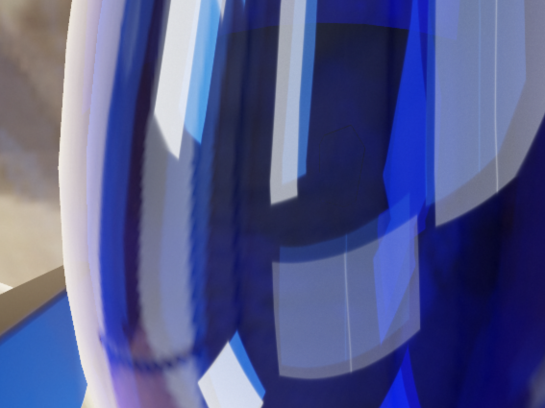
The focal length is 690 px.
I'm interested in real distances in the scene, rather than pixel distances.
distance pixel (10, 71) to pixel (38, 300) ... 4 centimetres
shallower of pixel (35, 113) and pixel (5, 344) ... pixel (5, 344)
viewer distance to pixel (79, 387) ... 10 centimetres
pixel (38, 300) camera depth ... 9 centimetres
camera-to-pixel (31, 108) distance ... 11 centimetres
